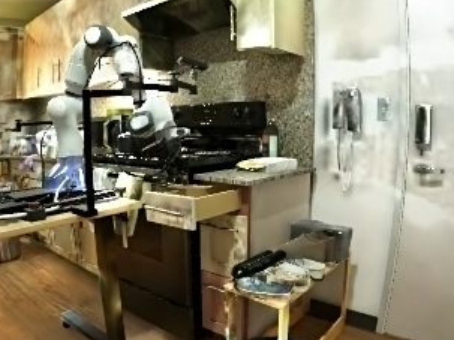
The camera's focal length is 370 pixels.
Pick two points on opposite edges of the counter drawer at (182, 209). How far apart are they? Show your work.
Actual size ≈ 37.7 cm
Opposite edges: (146, 213), (241, 205)
Size in pixels = sqrt((241 - 146)^2 + (213 - 205)^2) = 95 px
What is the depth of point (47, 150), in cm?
257.4
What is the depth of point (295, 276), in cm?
137.9
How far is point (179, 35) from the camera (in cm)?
226.8
